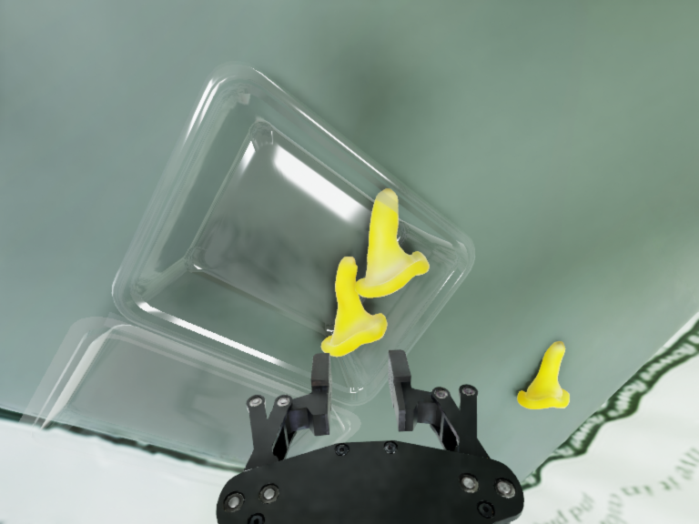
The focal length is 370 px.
**Question:** From this vantage point, how far off is the yellow mushroom seen at (x=381, y=279)?
**Answer:** Approx. 22.1cm.

**Question:** what depth is pixel (x=678, y=132) at
**Answer:** Approx. 25.5cm.

**Question:** Distance from camera to pixel (x=88, y=176): does it exceed 28cm?
**Answer:** No.

